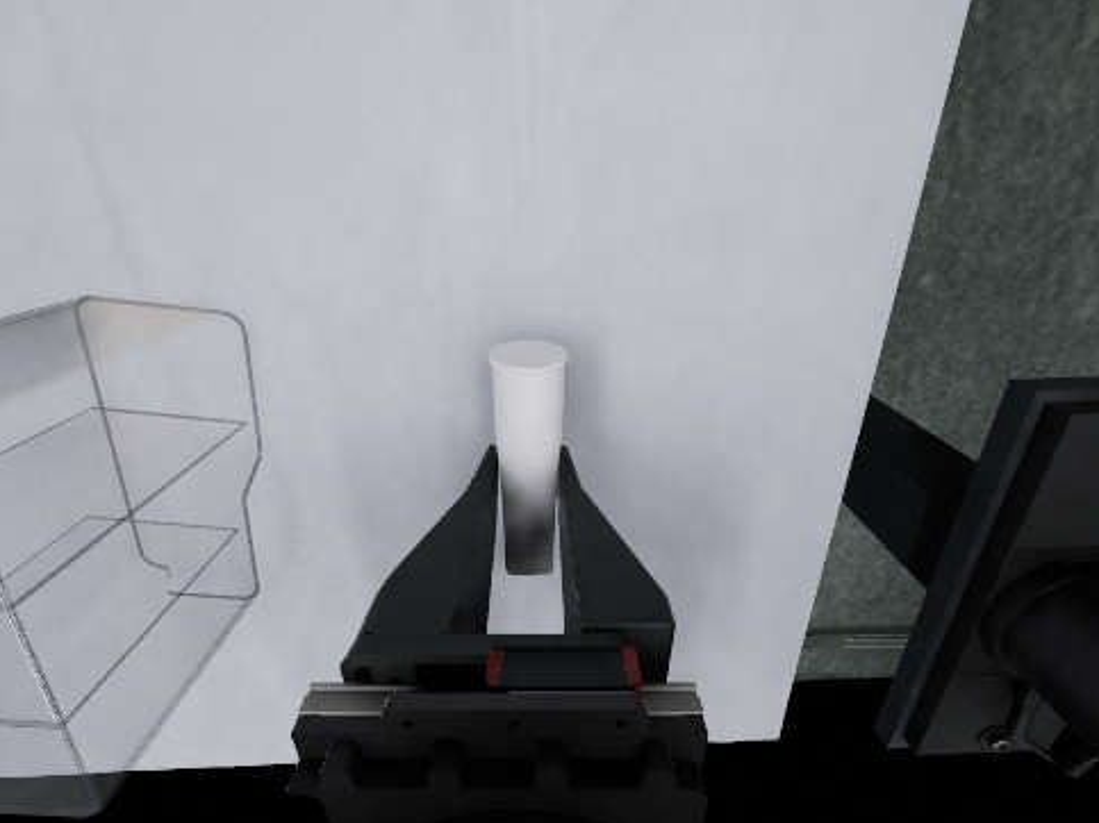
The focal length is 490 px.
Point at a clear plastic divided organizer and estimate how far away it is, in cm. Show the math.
Position in the image: (117, 492)
Endpoints: (38, 306), (38, 815)
Size in pixels = 815 - 306 = 509 px
Physical size ~ 14.6 cm
Depth = focal length * physical size / size in pixels = 490 * 14.6 / 509 = 14.1 cm
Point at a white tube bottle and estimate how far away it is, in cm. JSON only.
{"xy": [535, 394], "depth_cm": 14.9}
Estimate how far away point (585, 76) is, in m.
0.155
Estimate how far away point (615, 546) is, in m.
0.128
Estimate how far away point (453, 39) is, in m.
0.150
